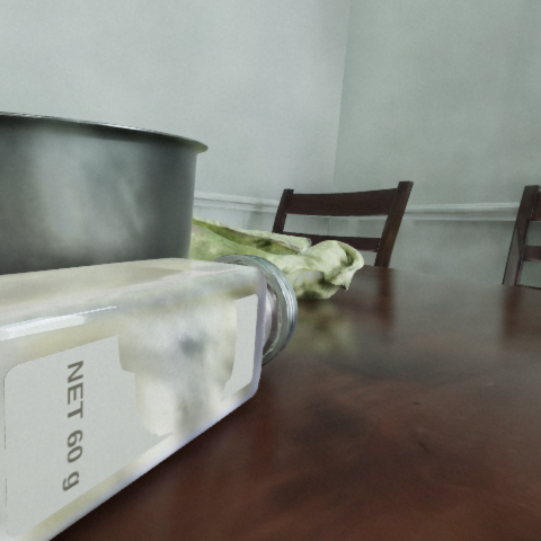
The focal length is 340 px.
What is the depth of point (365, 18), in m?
1.309
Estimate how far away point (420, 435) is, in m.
0.096
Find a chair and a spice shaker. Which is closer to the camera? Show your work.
Chair: at (383, 207), depth ≈ 87.4 cm
Spice shaker: at (130, 371), depth ≈ 6.5 cm
Compare the depths: 6.5 < 87.4
Closer: spice shaker
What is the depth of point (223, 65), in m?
1.133
